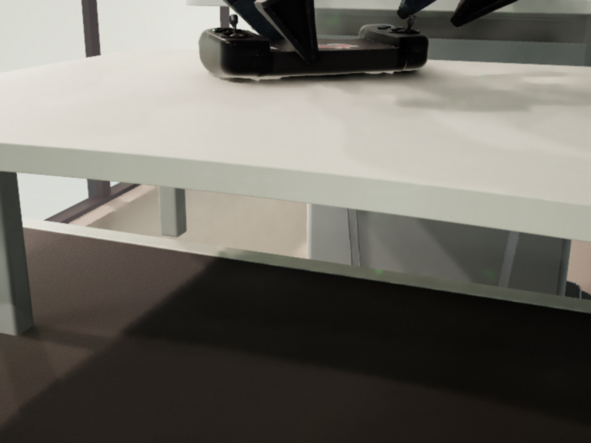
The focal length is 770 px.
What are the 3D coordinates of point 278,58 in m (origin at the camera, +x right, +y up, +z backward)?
(-0.016, 0.147, -0.694)

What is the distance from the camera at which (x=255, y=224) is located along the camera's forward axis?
244.3 centimetres

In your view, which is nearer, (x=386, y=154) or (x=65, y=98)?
(x=386, y=154)

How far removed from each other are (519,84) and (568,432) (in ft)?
1.033

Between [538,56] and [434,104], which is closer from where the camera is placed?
[434,104]

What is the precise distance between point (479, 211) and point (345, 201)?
0.068 meters

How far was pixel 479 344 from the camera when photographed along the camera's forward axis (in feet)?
2.173

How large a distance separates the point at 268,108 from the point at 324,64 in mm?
157

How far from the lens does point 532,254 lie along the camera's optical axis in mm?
1143

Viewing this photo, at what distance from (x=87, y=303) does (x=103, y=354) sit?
11.0 cm

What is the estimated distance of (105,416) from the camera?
555 mm

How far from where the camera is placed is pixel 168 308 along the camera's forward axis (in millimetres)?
729

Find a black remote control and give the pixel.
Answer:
[382,54]

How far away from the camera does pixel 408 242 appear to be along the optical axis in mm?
1205

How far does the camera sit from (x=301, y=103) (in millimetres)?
598

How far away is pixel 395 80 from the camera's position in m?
0.723

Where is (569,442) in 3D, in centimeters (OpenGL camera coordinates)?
(18.8, -15.2, -52.8)

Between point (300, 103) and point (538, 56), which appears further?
point (538, 56)
